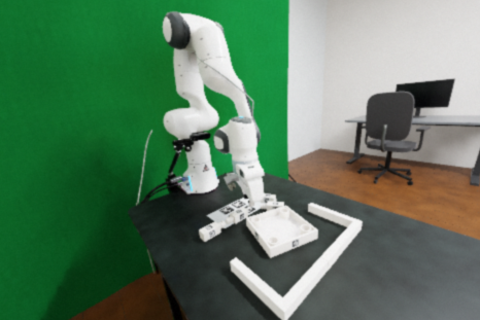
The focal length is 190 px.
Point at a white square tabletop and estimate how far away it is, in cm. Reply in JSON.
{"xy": [285, 236], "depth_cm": 58.4}
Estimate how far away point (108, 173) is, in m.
1.106
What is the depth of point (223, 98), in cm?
151.3
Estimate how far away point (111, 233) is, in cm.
118.3
